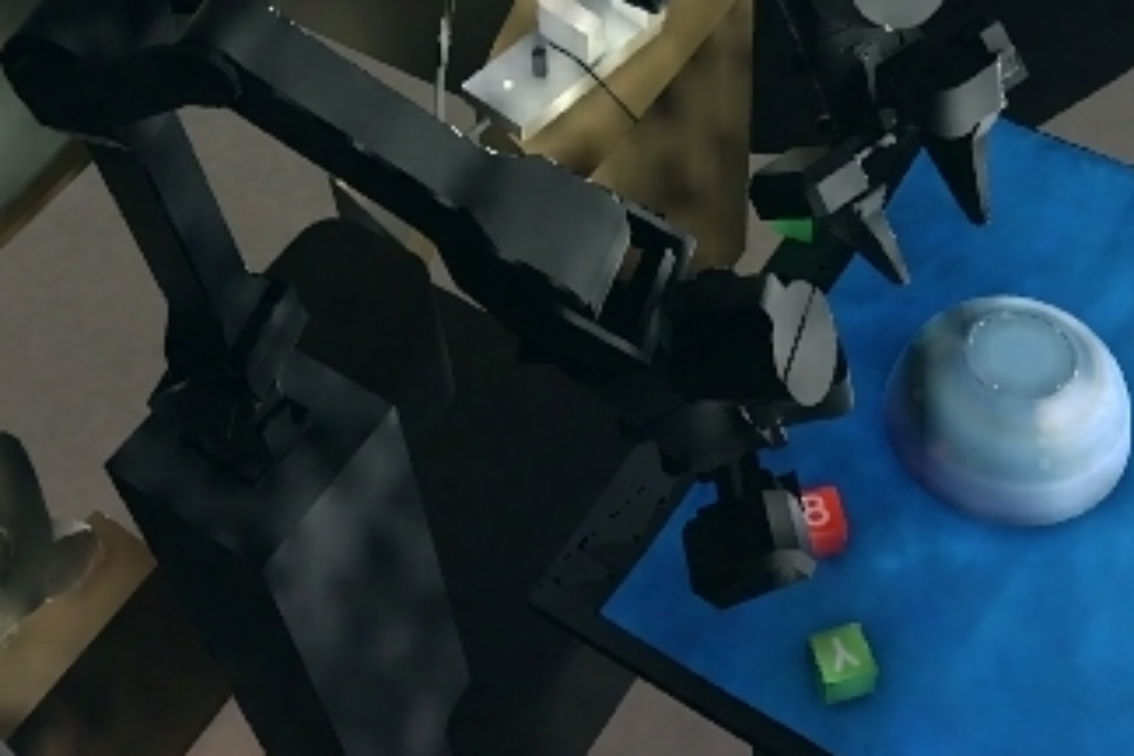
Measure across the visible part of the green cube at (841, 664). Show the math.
Actual size ~ 3.7 cm
Opposite edges: (831, 630), (850, 696)
Apparent size = sqrt((850 - 831)**2 + (696 - 630)**2) = 69 px
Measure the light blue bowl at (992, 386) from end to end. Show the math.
Actual size ~ 14.2 cm
Opposite edges: (882, 411), (1130, 411)
Apparent size = 1130 - 882 = 248 px
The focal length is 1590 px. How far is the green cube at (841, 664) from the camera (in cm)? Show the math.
Distance from the camera = focal length * actual size / apparent size = 1590 * 3.7 / 69 = 85.3 cm
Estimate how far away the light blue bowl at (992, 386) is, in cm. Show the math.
Distance from the camera = focal length * actual size / apparent size = 1590 * 14.2 / 248 = 91.0 cm
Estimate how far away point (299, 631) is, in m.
1.07
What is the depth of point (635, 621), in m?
0.94
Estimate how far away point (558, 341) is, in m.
0.74
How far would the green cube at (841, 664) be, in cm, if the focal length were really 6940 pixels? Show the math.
Distance from the camera = focal length * actual size / apparent size = 6940 * 3.7 / 69 = 372.1 cm
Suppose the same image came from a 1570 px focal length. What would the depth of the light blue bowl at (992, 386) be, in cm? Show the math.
Distance from the camera = focal length * actual size / apparent size = 1570 * 14.2 / 248 = 89.9 cm
